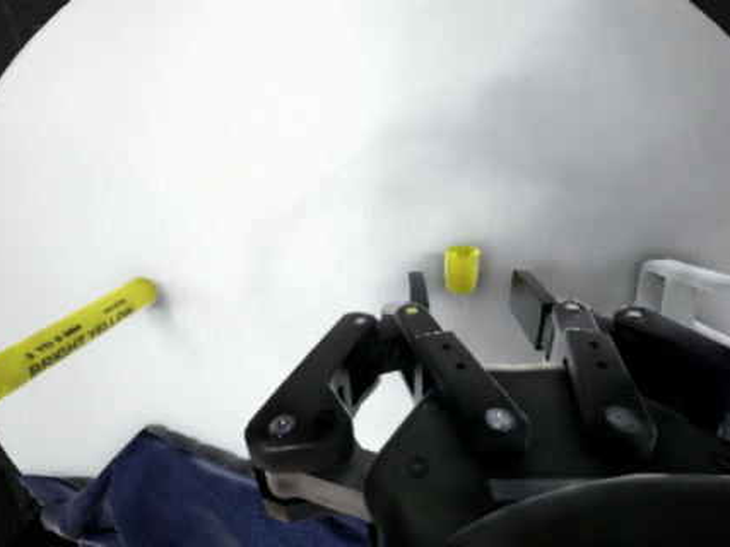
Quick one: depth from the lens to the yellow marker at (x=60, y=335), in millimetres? About 169 millimetres.
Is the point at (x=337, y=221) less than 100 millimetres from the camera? No.
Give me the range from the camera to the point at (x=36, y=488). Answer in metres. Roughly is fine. Roughly 0.31 metres from the viewpoint.
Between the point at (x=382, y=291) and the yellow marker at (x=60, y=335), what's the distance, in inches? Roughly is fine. I get 6 inches.
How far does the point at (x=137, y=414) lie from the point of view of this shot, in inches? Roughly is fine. I'd say 11 inches.
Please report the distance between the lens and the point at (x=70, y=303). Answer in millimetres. 240 millimetres, roughly.
